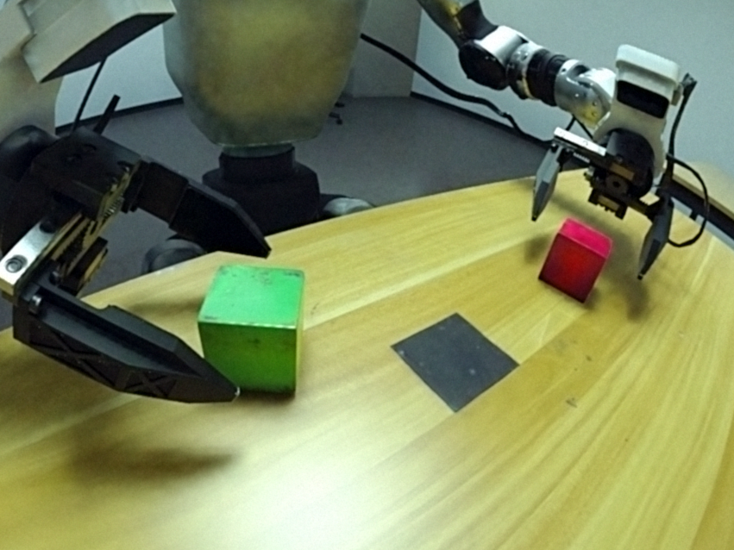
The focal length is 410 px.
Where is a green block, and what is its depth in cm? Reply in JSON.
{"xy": [246, 330], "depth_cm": 15.3}
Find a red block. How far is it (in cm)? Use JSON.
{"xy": [581, 243], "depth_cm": 22.2}
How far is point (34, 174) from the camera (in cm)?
10.7
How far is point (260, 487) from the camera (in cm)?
14.4
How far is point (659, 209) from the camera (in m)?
0.227
